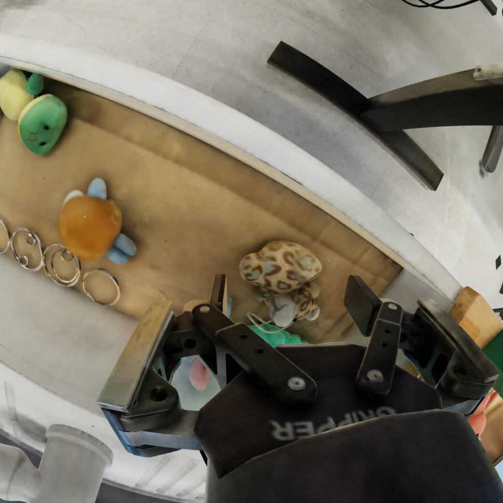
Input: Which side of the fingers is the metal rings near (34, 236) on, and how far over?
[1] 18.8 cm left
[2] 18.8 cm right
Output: 1
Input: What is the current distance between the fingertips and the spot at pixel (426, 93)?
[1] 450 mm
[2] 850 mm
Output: 1
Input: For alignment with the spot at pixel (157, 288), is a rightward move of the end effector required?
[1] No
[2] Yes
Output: 1
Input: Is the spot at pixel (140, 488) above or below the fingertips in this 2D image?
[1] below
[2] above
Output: 1
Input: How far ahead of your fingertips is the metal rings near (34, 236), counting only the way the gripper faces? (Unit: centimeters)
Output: 0.6 cm
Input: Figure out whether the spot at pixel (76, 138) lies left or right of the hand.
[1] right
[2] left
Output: 2
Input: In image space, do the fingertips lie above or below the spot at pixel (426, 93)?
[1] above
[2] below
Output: 2
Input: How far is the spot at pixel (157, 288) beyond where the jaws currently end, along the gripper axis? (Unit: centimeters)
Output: 2.4 cm
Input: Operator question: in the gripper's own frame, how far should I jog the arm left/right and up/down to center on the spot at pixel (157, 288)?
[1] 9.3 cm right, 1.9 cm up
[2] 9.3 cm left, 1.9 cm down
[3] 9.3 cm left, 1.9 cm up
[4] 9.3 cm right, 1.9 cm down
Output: 2
